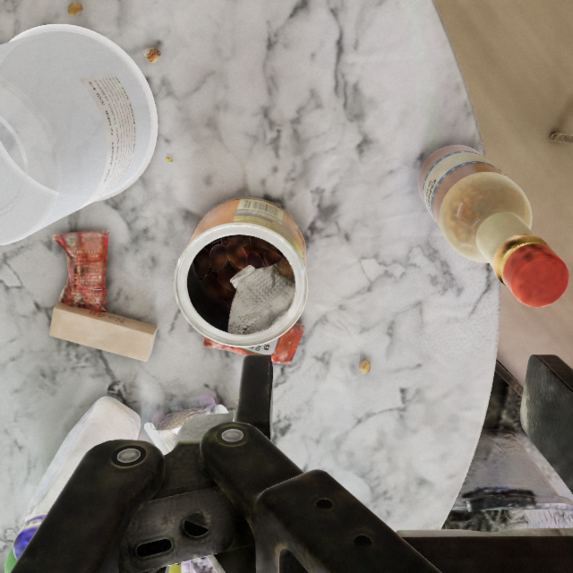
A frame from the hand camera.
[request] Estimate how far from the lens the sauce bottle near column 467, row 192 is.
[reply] 325 mm
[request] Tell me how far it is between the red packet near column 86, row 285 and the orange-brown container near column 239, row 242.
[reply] 122 mm
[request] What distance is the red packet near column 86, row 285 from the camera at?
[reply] 453 mm
